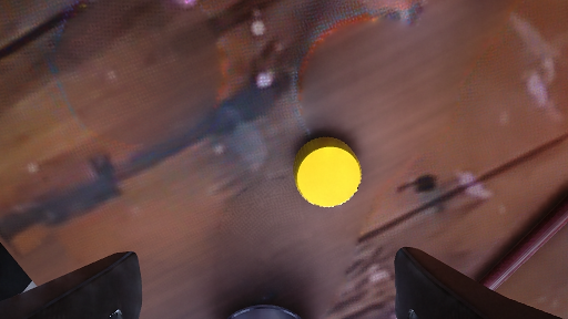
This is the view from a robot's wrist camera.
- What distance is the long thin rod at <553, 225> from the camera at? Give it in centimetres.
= 23.5
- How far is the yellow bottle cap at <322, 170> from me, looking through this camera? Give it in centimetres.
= 21.4
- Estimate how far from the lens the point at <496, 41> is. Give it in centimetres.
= 21.5
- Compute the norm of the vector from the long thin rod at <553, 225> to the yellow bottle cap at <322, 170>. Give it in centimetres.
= 12.2
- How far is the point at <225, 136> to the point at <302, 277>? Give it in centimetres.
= 8.5
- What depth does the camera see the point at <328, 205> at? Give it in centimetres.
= 22.0
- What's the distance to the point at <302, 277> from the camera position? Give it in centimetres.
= 24.6
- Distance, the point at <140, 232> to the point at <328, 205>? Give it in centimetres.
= 9.4
